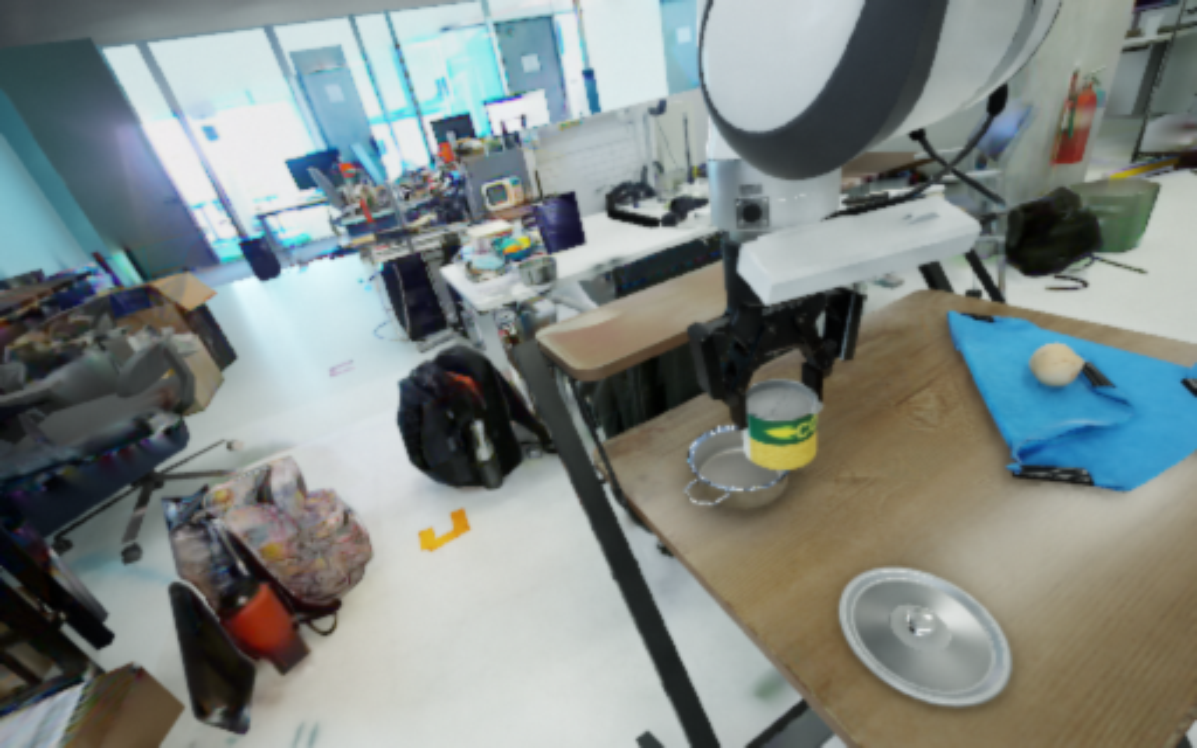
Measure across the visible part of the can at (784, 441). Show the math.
Physical size ≈ 6.0 cm
Edges: (743, 441), (815, 441)
Apparent size = 815 − 743 = 72 px
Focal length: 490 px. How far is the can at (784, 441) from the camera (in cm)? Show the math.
Depth = focal length × physical size ÷ apparent size = 490 × 6.0 ÷ 72 = 40.8 cm
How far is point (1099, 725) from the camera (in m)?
0.275
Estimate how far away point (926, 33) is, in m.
0.163
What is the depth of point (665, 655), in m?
0.532
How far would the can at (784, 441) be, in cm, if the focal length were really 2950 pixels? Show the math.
Depth = focal length × physical size ÷ apparent size = 2950 × 6.0 ÷ 72 = 245.8 cm
